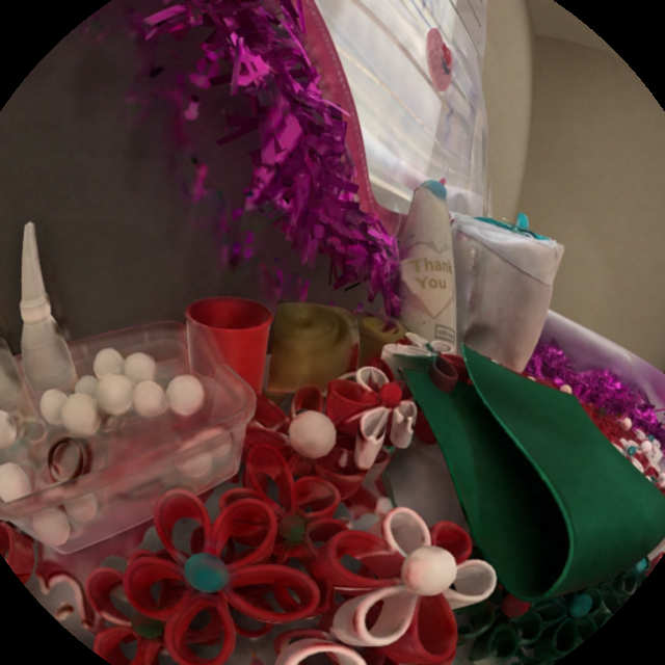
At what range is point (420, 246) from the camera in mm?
197

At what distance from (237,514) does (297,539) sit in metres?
0.018

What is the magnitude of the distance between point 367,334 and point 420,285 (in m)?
0.065

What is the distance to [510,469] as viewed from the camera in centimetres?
8.9

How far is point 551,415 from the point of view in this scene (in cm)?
11.3

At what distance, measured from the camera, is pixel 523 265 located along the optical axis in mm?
177

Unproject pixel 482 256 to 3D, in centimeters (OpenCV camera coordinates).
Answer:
(11.7, -6.0, 18.7)

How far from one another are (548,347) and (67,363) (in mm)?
411

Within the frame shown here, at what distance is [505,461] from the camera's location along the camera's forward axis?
92mm

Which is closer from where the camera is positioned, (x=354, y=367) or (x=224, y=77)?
(x=224, y=77)

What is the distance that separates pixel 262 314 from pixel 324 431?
6.1cm

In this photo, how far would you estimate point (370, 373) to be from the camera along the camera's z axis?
12.8cm

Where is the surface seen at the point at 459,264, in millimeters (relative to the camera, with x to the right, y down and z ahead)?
(109, -58, 214)

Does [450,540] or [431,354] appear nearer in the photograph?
[450,540]

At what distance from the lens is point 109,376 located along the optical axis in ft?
0.226

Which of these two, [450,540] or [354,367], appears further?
[354,367]

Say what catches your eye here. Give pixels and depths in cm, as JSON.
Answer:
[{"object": "folded green felt", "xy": [560, 519], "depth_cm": 6.6}, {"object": "small red cup", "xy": [239, 330], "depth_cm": 9.7}, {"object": "flower", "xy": [426, 558], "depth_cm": 4.4}, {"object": "purple tinsel arch", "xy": [309, 177], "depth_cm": 11.5}, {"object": "white pompom", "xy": [142, 402], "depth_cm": 7.0}]

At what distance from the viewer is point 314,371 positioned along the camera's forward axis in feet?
0.455
